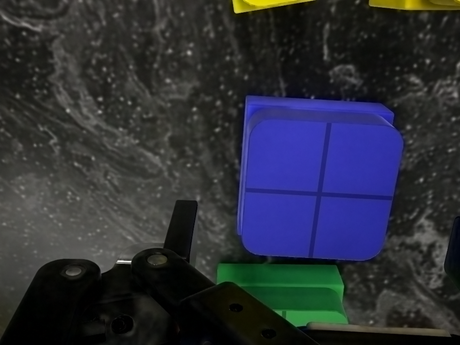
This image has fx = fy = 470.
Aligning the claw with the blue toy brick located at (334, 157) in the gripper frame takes 0.9 cm to the right and 1.6 cm up.
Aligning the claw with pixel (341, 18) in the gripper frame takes 1.5 cm to the right and 6.8 cm up.
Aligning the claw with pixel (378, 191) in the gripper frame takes 2.8 cm to the right and 0.2 cm up.
